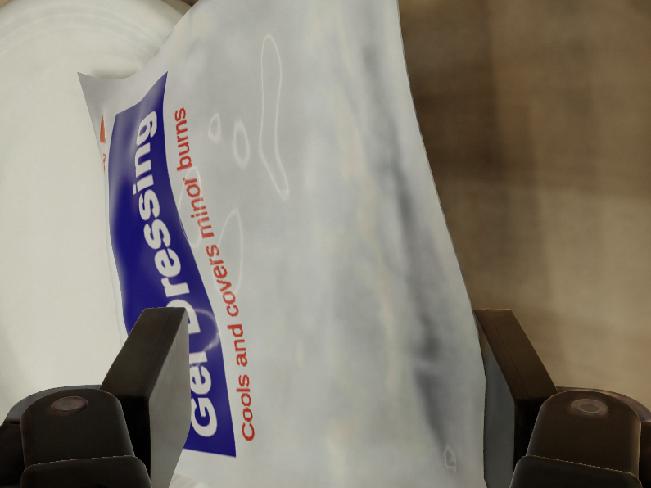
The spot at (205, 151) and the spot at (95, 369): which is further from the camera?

spot at (95, 369)

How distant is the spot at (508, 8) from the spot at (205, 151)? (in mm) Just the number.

71

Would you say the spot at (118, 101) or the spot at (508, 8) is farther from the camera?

spot at (118, 101)

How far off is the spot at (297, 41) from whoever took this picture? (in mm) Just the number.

170

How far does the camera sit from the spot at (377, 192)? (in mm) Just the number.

159

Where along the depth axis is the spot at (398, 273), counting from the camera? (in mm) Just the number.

156

